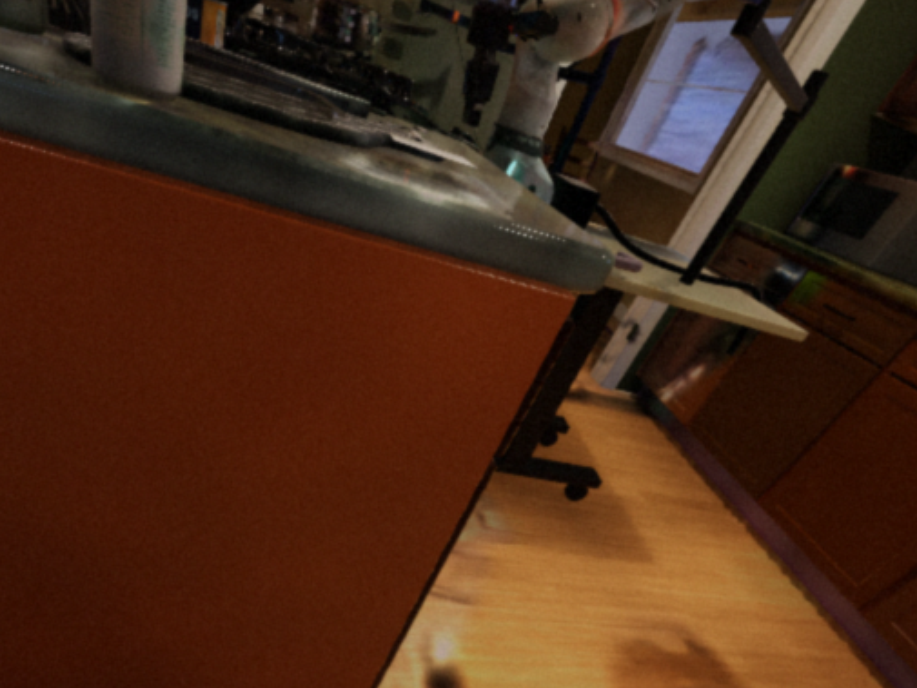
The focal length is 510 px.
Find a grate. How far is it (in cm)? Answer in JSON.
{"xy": [405, 100], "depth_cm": 86.1}
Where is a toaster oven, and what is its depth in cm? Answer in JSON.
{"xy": [912, 242], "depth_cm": 179.1}
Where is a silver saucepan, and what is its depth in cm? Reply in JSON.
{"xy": [335, 11], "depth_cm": 115.8}
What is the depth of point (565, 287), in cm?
40.6
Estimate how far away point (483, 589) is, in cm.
128.7
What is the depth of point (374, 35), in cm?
119.9
